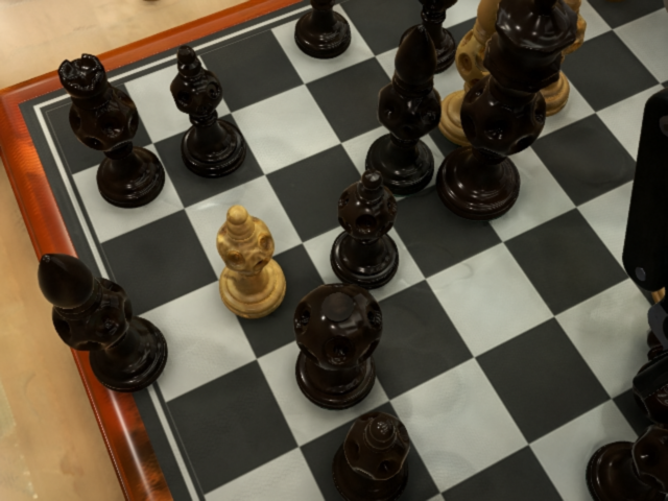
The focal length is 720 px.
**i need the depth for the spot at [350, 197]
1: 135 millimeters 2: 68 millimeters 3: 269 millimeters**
3

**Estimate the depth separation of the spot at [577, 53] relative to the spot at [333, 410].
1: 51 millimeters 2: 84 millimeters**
2

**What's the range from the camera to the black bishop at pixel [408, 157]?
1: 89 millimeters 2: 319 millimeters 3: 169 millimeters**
2

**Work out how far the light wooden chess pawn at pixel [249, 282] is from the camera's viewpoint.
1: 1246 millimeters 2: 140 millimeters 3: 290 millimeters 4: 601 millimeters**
3

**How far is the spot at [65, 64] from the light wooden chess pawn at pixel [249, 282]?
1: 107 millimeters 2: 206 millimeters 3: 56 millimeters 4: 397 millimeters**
1

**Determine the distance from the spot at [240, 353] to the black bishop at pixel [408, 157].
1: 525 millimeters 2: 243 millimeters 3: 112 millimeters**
3

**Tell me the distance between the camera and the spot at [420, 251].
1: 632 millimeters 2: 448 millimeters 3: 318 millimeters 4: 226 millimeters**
3

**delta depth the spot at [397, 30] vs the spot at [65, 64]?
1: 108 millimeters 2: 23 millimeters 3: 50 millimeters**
1

